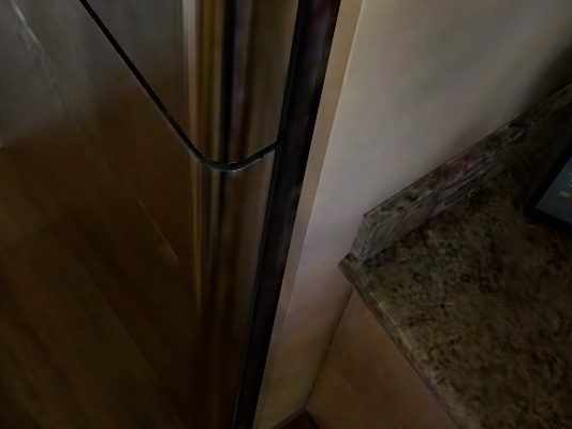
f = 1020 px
point [73, 389] camera range:
2.0 metres
how much farther point [75, 426] is than point [350, 271]:
0.8 metres
point [22, 91] to point [299, 312] depth separation:
0.2 metres
relative depth point [413, 212] wrt point [382, 15]:
0.4 metres
